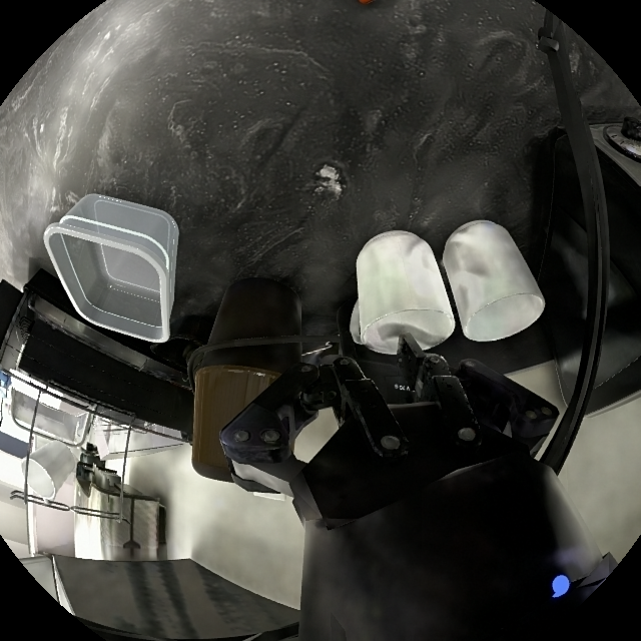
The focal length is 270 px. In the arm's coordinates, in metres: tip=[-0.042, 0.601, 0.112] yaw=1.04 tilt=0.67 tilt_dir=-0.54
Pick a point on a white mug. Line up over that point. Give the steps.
White mug: at (480, 267)
Spot straight below the gripper: (361, 231)
Gap right in the image: about 0.090 m
Gap up in the image: about 0.023 m (as if seen from straight overhead; perspective puts the point's pixel below the landing spot)
Image right, in the arm's axes = (cos(yaw), sin(yaw)) = (cos(1.04), sin(1.04)) = (0.506, 0.862)
Image up, in the arm's axes = (-sin(yaw), cos(yaw)) = (-0.862, 0.506)
Move = gap right * image right + gap up * image up = 0.090 * (0.506, 0.862) + 0.023 * (-0.862, 0.506) = (0.026, 0.089) m
Goal = tip + move = (-0.042, 0.601) + (0.026, 0.089) = (-0.016, 0.690) m
Length of the move = sqrt(0.026^2 + 0.089^2) = 0.093 m
Lined up already (within 0.02 m)? 0.093 >= 0.02, so no
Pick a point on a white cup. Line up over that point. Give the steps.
White cup: at (416, 284)
Spot straight below the gripper: (361, 231)
Gap right in the image: about 0.034 m
Gap up in the image: about 0.012 m (as if seen from straight overhead; perspective puts the point's pixel below the landing spot)
Image right, in the arm's axes = (cos(yaw), sin(yaw)) = (cos(1.04), sin(1.04)) = (0.506, 0.862)
Image up, in the arm's axes = (-sin(yaw), cos(yaw)) = (-0.862, 0.506)
Move = gap right * image right + gap up * image up = 0.034 * (0.506, 0.862) + 0.012 * (-0.862, 0.506) = (0.007, 0.035) m
Goal = tip + move = (-0.042, 0.601) + (0.007, 0.035) = (-0.035, 0.636) m
Length of the move = sqrt(0.007^2 + 0.035^2) = 0.036 m
Lined up already (within 0.02 m)? 0.036 >= 0.02, so no
